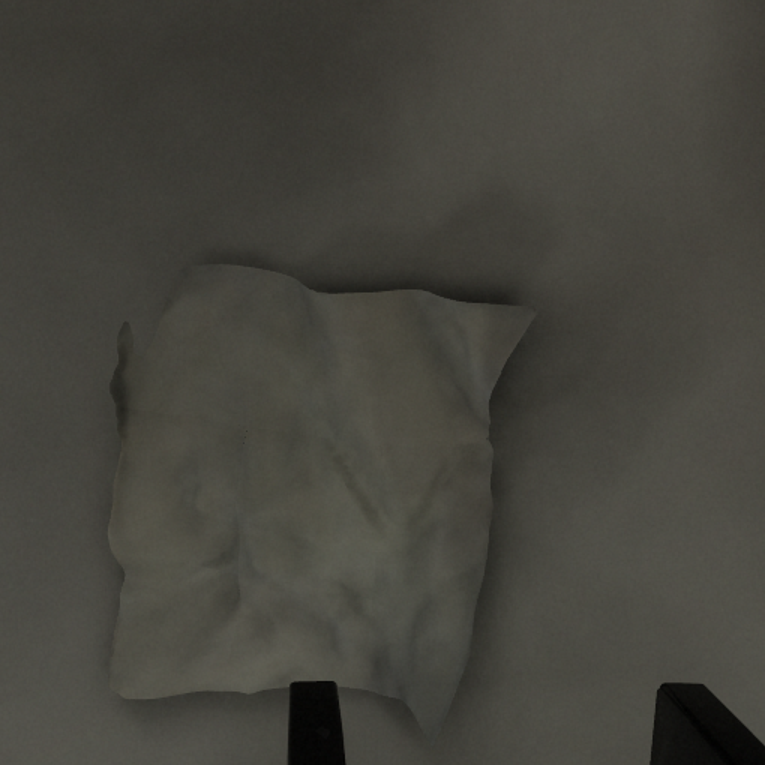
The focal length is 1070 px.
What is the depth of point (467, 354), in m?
0.236
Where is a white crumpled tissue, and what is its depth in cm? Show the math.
Position in the image: (312, 524)
Edges: (271, 688), (331, 294)
Apparent size = √((331 - 271)² + (688 - 294)²) = 399 px
Physical size ≈ 10.3 cm
Depth = focal length · physical size / apparent size = 1070 · 10.3 / 399 = 27.6 cm
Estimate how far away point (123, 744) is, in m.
0.315
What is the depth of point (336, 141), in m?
0.254
